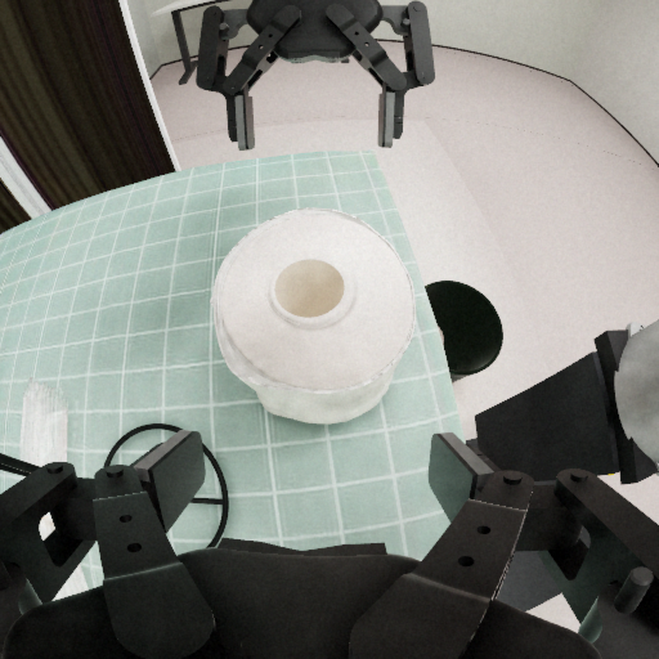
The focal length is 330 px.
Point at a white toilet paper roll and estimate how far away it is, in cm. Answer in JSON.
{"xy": [306, 330], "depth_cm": 17.7}
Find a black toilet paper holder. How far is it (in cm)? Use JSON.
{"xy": [211, 457], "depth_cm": 23.7}
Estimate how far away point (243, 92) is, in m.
0.16
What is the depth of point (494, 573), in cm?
3.2
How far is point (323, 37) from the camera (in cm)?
13.8
